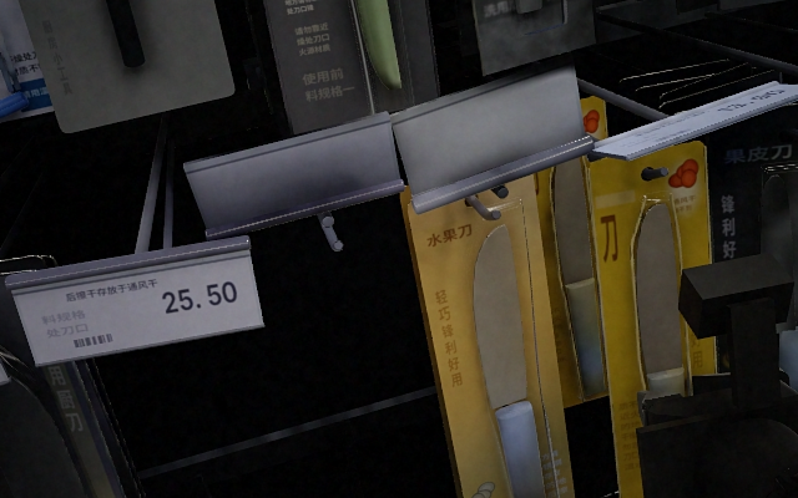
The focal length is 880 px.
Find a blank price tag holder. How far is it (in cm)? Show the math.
Position in the image: (521, 111)
Endpoints: (402, 165), (581, 103)
Apparent span = √((581 - 402)² + (165 - 103)²) = 189 px
Real span ≈ 8.5 cm
Depth = focal length × real span / apparent span = 880 × 8.5 / 189 = 39.6 cm
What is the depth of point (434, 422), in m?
0.982
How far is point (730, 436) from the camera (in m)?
0.405
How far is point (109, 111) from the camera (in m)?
0.457
